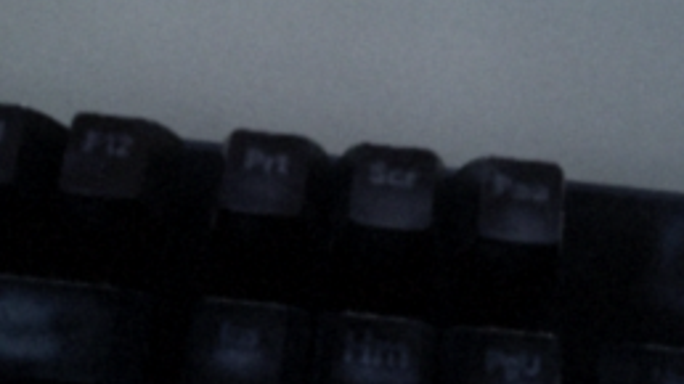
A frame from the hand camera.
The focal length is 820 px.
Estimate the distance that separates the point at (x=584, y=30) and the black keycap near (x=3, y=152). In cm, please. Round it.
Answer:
11
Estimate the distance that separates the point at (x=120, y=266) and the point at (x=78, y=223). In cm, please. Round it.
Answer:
1
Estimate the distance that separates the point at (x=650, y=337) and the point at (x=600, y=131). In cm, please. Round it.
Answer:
5
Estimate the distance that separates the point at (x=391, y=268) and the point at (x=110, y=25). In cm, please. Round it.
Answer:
8
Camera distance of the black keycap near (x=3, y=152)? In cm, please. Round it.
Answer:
12
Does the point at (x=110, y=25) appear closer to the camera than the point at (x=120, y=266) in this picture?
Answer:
Nope
